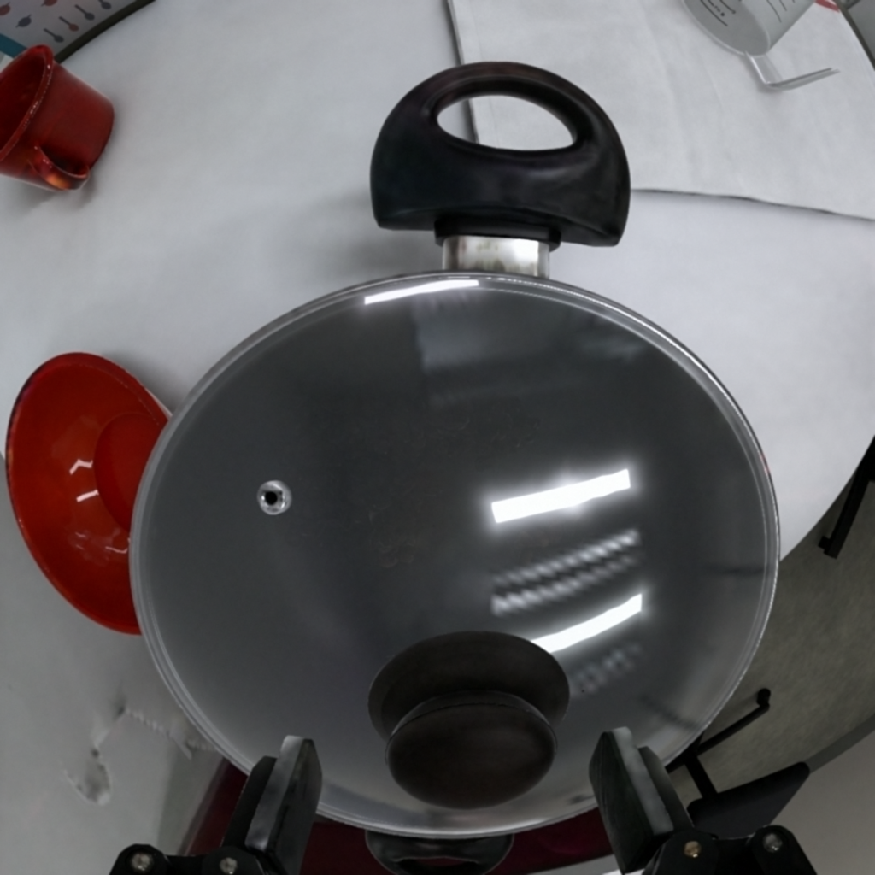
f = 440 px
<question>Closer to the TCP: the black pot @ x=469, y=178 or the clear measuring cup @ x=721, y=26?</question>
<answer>Closest is the black pot.</answer>
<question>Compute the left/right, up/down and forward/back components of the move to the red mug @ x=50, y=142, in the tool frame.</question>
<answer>The gripper should go 0.239 m left, 0.249 m up and 0.092 m forward.</answer>
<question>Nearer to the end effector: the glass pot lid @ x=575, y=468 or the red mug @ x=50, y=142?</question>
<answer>Go with the glass pot lid.</answer>
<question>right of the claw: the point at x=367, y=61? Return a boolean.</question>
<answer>false</answer>
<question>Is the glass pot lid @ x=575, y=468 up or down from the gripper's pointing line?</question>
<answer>The gripper should go up.</answer>
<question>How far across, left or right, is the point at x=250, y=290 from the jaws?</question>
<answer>From here, 0.107 m left.</answer>
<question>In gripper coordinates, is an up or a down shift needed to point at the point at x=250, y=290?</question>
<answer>In the gripper frame, the vertical direction toward the point at x=250, y=290 is up.</answer>
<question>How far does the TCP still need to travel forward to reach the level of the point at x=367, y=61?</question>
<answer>About 0.141 m, forward only.</answer>
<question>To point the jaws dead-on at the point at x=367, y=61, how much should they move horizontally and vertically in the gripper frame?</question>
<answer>Aligning the claw with the point at x=367, y=61 in gripper coordinates takes 0.047 m left and 0.283 m up.</answer>
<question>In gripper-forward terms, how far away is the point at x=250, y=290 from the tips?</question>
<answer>0.142 m or so.</answer>
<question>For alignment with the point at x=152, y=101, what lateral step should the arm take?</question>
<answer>0.197 m left, more or less.</answer>
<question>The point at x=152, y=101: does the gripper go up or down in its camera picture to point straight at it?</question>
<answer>The answer is up.</answer>
